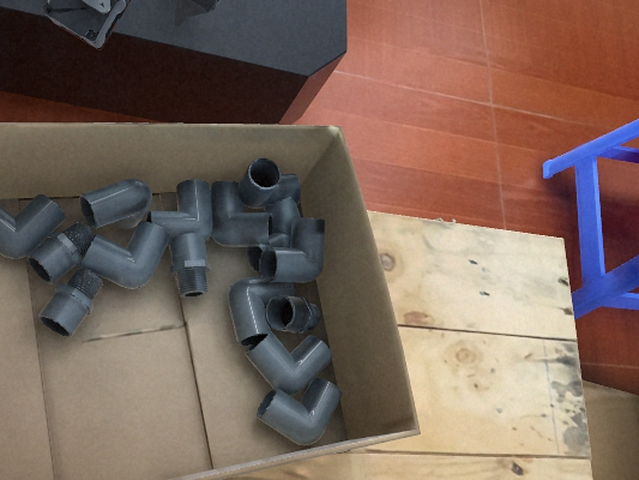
[INFO] range to the gray pipe elbow seen at x=152, y=238: 21.2 inches
[INFO] the spot at x=132, y=22 depth value: 41.0 inches
[INFO] the blue plastic stool seen at x=614, y=282 or the gray adapter seen at x=276, y=317 farther away: the blue plastic stool
[INFO] far object the spot at x=270, y=340 vs the spot at x=84, y=100: the spot at x=84, y=100
[INFO] depth reading for the spot at x=323, y=421: 21.3 inches
